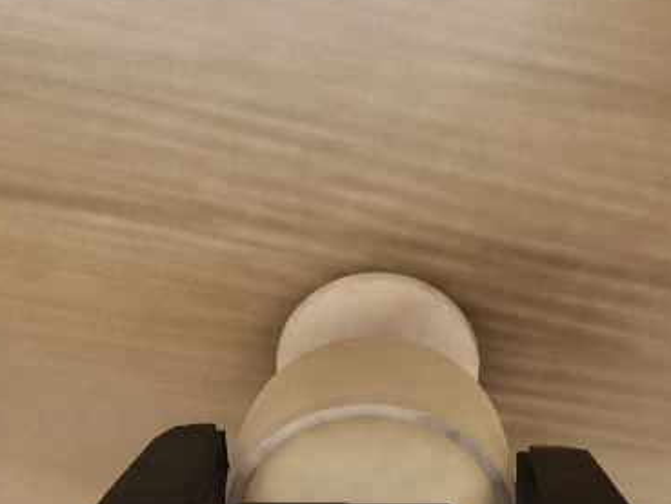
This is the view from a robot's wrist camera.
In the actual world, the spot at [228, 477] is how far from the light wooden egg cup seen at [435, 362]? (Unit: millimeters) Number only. 39
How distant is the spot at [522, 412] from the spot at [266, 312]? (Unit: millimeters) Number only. 58
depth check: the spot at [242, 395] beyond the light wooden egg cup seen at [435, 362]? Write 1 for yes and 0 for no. 1
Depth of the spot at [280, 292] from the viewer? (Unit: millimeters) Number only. 228
